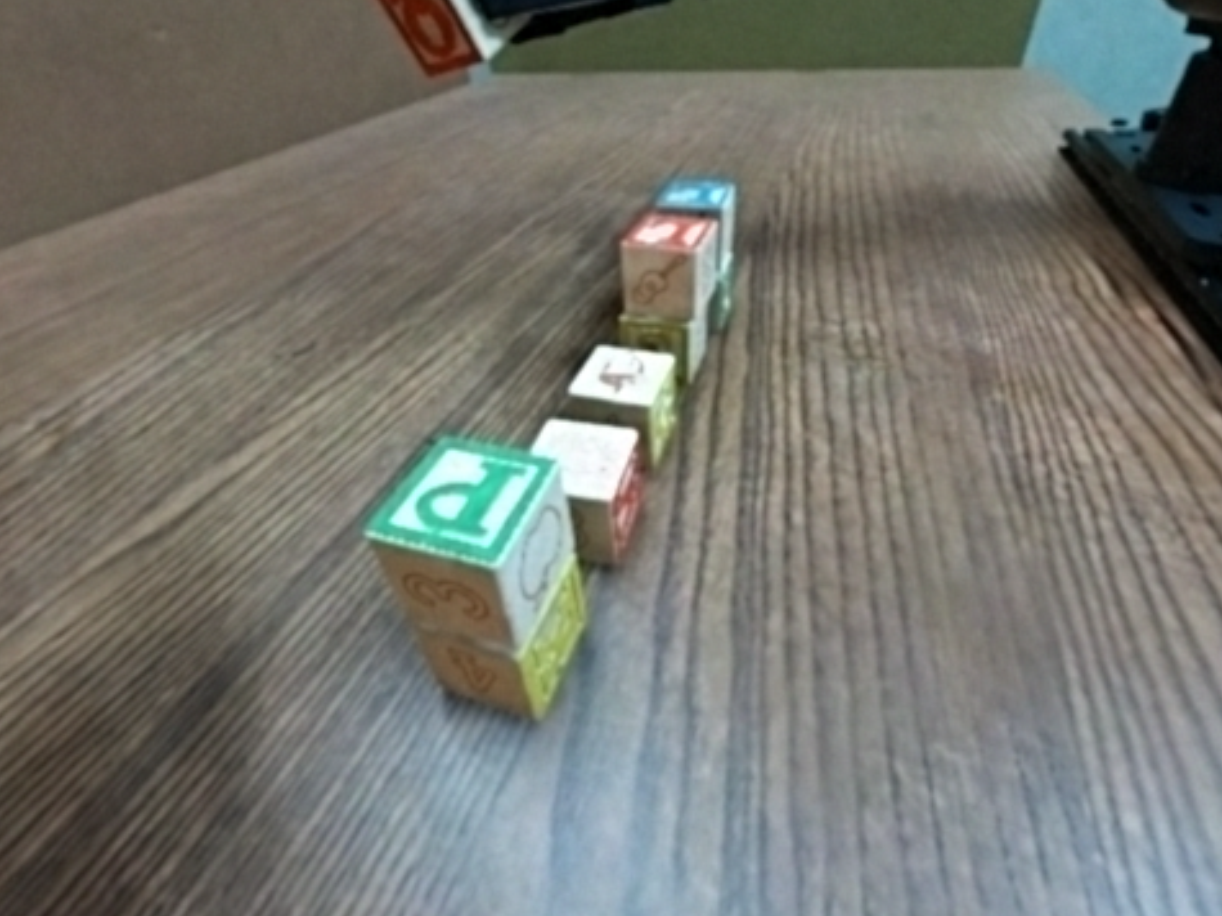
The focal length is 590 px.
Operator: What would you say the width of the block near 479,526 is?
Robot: 4.2 cm
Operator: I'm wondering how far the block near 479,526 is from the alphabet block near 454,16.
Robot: 15.2 cm
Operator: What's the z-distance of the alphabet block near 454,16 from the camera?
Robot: 17.4 cm
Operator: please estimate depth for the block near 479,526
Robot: 11.4 cm
